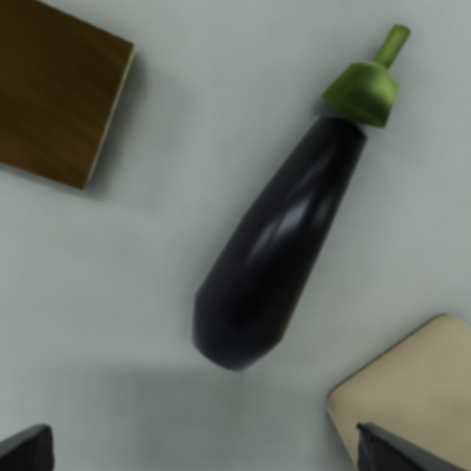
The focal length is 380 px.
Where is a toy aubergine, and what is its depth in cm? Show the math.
Position in the image: (272, 234)
Edge pixels: (215, 363), (360, 63)
Span in pixels = √((360 - 215)² + (363 - 63)²) = 333 px
True span ≈ 14.6 cm
Depth = focal length × true span / span in pixels = 380 × 14.6 / 333 = 16.7 cm
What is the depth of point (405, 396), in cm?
21.2
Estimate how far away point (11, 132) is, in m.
0.152
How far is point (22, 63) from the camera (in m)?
0.145
